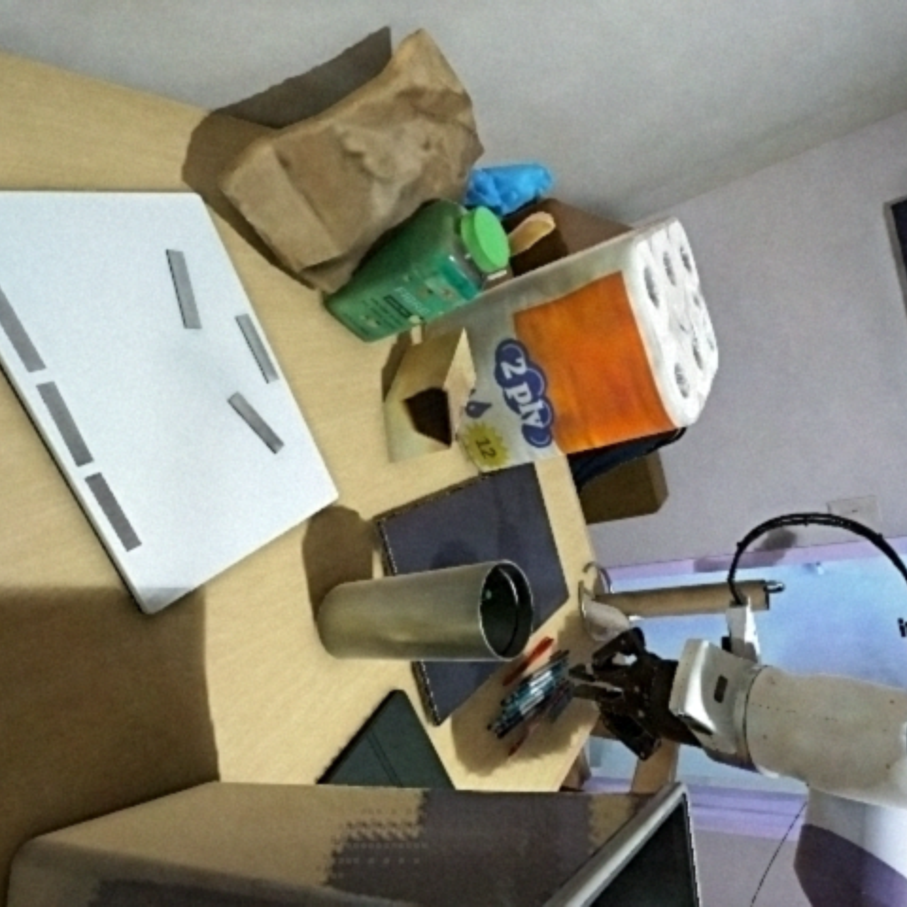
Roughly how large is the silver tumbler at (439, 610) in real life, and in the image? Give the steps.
Actual span ≈ 19.8 cm
Endpoints: (319, 610), (532, 610)
Apparent span = 532 − 319 = 213 px
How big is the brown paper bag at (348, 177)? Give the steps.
Actual span ≈ 23.1 cm
Endpoints: (262, 238), (468, 95)
Apparent span = √((468 − 262)² + (238 − 95)²) = 251 px
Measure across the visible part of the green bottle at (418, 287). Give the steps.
Actual span ≈ 8.4 cm
Endpoints: (385, 247), (441, 314)
Apparent span = √((441 − 385)² + (314 − 247)²) = 87 px
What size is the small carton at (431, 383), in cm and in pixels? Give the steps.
Actual span ≈ 16.2 cm
Endpoints: (405, 458), (451, 330)
Apparent span = √((451 − 405)² + (458 − 330)²) = 136 px
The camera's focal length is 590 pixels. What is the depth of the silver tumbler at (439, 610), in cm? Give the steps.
Depth = focal length × actual span / apparent span = 590 × 19.8 / 213 = 54.8 cm
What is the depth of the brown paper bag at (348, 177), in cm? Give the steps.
Depth = focal length × actual span / apparent span = 590 × 23.1 / 251 = 54.3 cm
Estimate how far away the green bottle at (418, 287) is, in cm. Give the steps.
Depth = focal length × actual span / apparent span = 590 × 8.4 / 87 = 57.0 cm
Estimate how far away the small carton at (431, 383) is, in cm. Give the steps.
Depth = focal length × actual span / apparent span = 590 × 16.2 / 136 = 70.3 cm
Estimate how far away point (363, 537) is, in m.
0.619
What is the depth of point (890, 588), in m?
2.045
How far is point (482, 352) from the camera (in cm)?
72.4
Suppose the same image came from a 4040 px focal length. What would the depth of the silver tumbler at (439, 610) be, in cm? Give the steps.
Depth = focal length × actual span / apparent span = 4040 × 19.8 / 213 = 375.5 cm
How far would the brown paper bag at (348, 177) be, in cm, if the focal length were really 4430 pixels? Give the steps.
Depth = focal length × actual span / apparent span = 4430 × 23.1 / 251 = 407.7 cm
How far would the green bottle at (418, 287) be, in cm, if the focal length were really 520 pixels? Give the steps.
Depth = focal length × actual span / apparent span = 520 × 8.4 / 87 = 50.2 cm
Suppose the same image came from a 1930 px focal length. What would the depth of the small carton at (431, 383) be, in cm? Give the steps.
Depth = focal length × actual span / apparent span = 1930 × 16.2 / 136 = 229.9 cm
